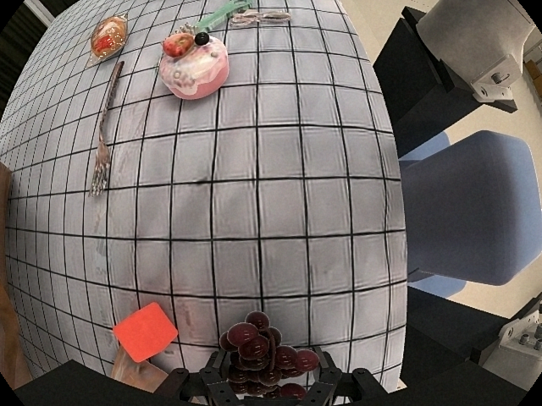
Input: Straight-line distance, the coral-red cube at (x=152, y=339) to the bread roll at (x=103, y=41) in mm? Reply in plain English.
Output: It's about 335 mm.
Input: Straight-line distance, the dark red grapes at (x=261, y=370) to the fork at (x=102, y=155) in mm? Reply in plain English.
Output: It's about 245 mm.
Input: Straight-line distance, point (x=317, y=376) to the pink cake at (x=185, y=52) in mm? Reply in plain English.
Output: It's about 285 mm.
